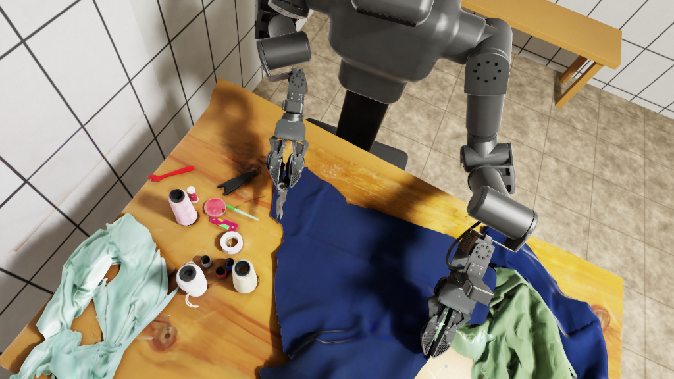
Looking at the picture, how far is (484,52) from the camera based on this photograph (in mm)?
754

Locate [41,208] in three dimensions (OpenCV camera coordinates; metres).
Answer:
(-0.889, 0.058, 1.144)

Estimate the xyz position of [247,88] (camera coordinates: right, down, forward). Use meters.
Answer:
(-0.518, -0.583, 2.196)

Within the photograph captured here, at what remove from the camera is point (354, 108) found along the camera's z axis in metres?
1.302

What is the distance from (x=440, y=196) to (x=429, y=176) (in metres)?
1.078

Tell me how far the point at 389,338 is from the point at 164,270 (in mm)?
555

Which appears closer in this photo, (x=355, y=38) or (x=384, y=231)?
(x=355, y=38)

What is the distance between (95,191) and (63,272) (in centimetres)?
56.8

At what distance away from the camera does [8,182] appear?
3.288 feet

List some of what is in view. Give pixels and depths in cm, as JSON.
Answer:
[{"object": "pink thread cone", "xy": [188, 218], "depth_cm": 95.1}, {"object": "black notched tapered slab", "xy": [235, 182], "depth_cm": 105.2}, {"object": "cream thread cone", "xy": [242, 284], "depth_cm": 85.5}, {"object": "mint fabric", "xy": [134, 298], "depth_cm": 85.9}, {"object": "white thread cone", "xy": [187, 272], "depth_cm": 82.0}]

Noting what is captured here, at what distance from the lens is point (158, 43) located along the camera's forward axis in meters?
1.320

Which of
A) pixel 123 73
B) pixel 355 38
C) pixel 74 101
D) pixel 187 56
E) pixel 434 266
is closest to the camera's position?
pixel 355 38

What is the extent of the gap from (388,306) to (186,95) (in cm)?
124.8

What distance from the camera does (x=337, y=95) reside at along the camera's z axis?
2379 millimetres

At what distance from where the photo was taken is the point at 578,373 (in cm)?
93.4

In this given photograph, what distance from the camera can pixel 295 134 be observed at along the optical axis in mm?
938

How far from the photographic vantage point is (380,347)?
0.849m

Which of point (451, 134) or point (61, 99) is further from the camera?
point (451, 134)
